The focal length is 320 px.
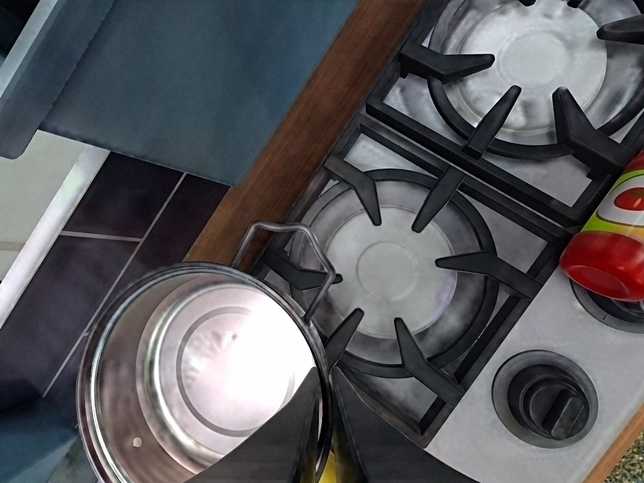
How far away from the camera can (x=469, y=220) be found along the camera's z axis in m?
0.166

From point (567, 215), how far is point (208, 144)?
0.172 meters

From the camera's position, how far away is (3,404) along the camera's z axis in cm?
16.1

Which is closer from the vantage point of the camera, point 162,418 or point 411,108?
point 162,418

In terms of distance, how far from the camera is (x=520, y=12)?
174 millimetres

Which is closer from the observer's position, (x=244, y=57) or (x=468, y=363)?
(x=244, y=57)

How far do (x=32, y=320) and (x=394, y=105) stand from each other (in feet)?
0.716

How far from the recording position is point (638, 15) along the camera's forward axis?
0.151 meters

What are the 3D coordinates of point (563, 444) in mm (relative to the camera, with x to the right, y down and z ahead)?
(123, 103, 161)

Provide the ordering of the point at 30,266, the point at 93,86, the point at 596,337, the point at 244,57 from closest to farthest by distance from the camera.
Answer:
the point at 93,86, the point at 244,57, the point at 30,266, the point at 596,337

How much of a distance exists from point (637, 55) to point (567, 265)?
126mm

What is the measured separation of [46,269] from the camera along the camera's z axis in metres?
0.137

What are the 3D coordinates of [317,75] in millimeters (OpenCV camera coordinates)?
(-3, -113, 215)

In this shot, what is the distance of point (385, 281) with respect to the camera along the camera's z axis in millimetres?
178

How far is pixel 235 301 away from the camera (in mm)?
140

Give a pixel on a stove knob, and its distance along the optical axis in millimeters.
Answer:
(540, 386), 154 millimeters

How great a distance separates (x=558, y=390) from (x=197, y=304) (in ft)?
0.575

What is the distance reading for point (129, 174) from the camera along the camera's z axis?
14.5 centimetres
